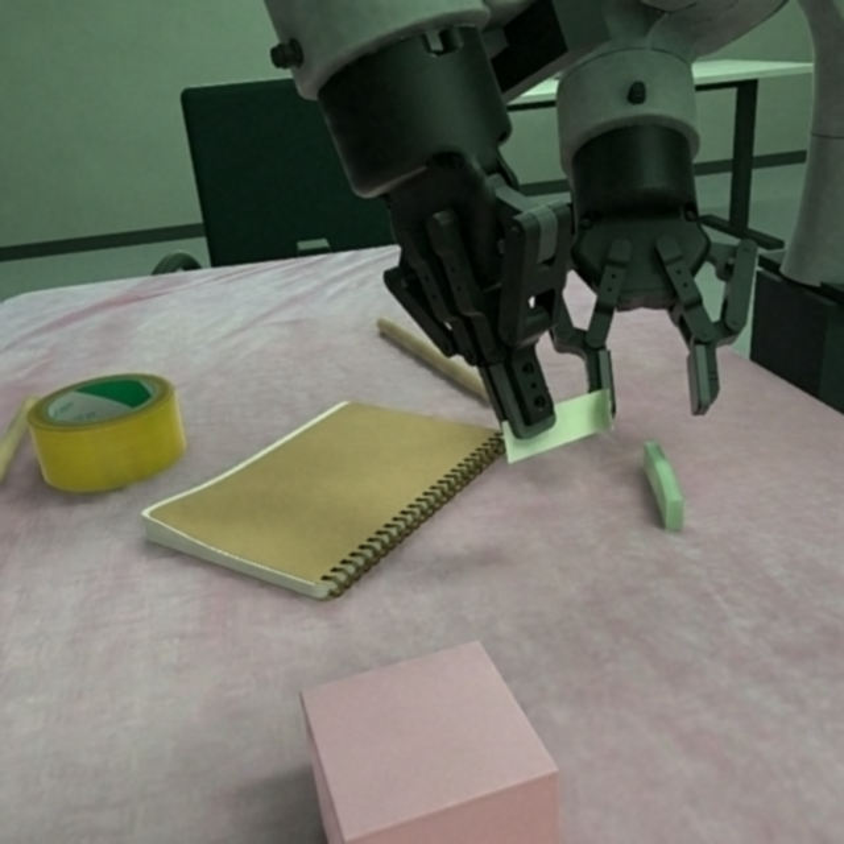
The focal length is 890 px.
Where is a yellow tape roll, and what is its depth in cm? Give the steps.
Location: (110, 452)
Edges: (35, 450), (179, 414)
Size in pixels = √((179 - 35)² + (450 - 414)²) = 148 px
True size ≈ 10.0 cm
Distance = focal length × true size / size in pixels = 890 × 10.0 / 148 = 60.1 cm
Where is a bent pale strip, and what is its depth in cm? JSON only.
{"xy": [590, 418], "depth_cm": 42.5}
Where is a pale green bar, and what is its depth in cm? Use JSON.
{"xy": [666, 500], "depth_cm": 50.4}
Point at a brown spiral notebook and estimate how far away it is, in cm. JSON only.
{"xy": [310, 507], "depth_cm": 54.9}
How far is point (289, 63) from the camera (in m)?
0.357
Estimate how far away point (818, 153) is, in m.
0.859
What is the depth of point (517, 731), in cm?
28.8
